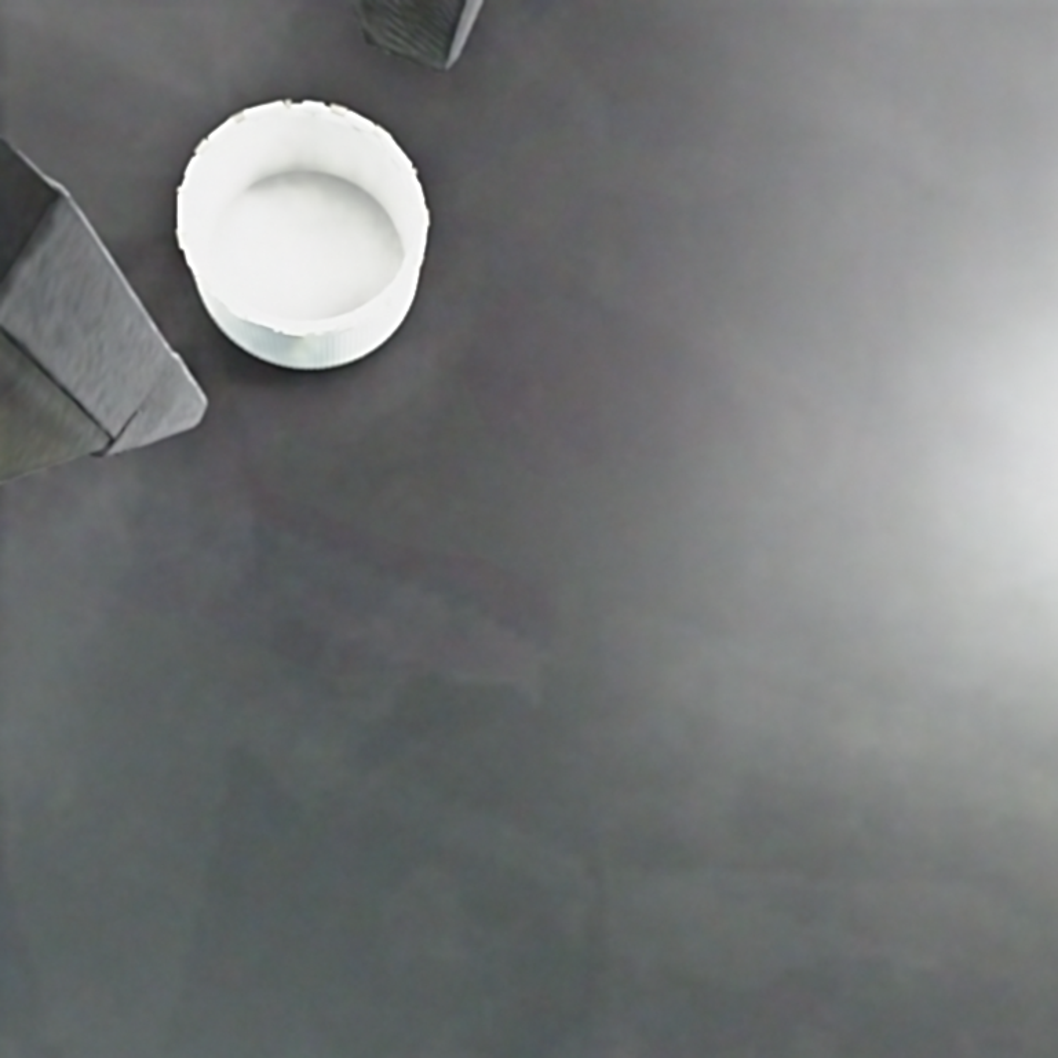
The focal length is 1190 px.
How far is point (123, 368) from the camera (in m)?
0.10
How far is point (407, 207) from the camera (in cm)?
15.5
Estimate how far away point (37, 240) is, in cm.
6.4
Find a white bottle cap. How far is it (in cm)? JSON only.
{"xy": [327, 252], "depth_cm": 16.4}
